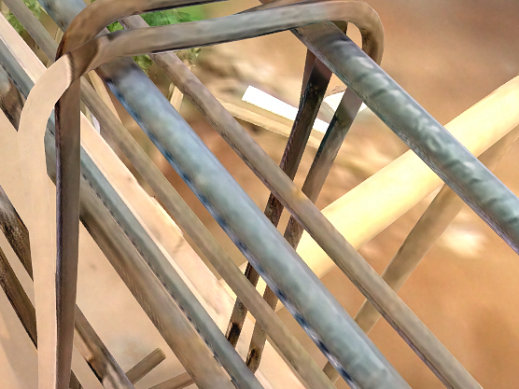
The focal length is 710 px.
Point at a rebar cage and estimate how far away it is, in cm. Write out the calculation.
Pixel: (375, 370)
Edges: (259, 274), (291, 246)
Apparent size = sqrt((291 - 259)**2 + (274 - 246)**2) = 43 px
Actual size ~ 1.1 cm
Distance from the camera = focal length * actual size / apparent size = 710 * 1.1 / 43 = 18.2 cm
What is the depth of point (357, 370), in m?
0.167
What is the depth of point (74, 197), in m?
0.236
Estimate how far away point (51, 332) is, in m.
0.280
